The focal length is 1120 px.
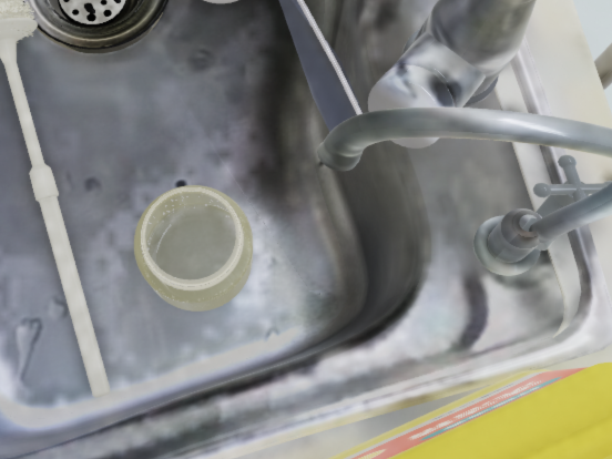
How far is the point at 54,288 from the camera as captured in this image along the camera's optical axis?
30.55 inches

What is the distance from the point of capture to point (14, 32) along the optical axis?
0.77 meters

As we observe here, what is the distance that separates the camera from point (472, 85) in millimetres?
548

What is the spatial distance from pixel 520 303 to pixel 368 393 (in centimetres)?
9.4

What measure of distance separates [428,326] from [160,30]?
340 mm

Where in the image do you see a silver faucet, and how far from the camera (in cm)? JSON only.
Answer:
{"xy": [458, 39], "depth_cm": 52.8}

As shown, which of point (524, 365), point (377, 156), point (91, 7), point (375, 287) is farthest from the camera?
point (91, 7)

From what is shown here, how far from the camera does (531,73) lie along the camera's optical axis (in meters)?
0.61

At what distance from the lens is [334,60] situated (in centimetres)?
51.3

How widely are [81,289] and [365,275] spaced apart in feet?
0.63

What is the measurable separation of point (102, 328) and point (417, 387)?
278mm

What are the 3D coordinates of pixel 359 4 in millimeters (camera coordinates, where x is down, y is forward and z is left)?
(-124, 619, -30)

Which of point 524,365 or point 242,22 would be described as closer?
point 524,365

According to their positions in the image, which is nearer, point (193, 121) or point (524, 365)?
point (524, 365)

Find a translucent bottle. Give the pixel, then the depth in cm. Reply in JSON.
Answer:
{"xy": [202, 242], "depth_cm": 78.5}

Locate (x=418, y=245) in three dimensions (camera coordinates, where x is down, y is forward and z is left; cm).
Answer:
(0.9, 60.2, -6.0)

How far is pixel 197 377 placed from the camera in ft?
2.48

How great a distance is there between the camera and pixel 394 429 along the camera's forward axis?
55.9 cm

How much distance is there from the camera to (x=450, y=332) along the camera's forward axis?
1.932ft
